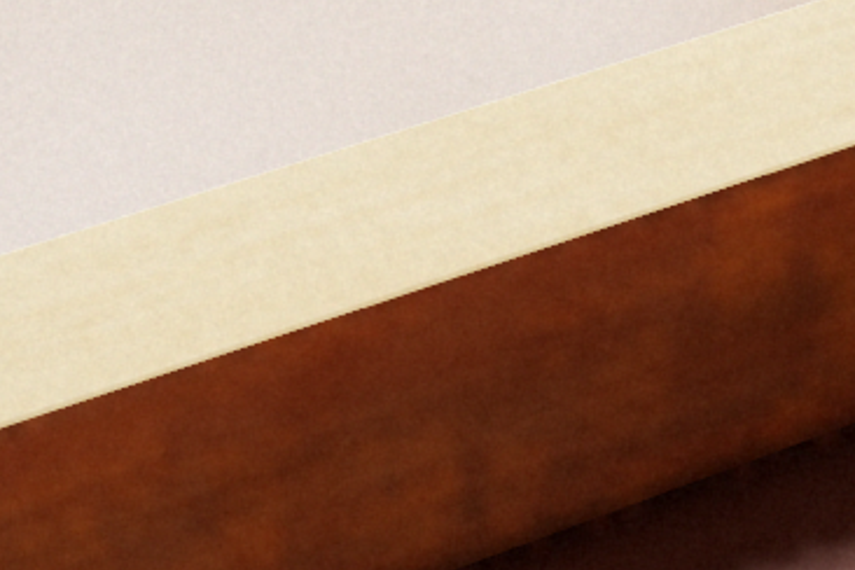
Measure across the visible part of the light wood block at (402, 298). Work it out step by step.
Actual size: about 4.6 cm
Endpoints: (347, 147), (496, 553)
Size in the image = sqrt((496 - 347)^2 + (553 - 147)^2) = 432 px
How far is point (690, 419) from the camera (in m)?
0.23
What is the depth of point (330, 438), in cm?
21.4
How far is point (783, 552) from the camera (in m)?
0.23
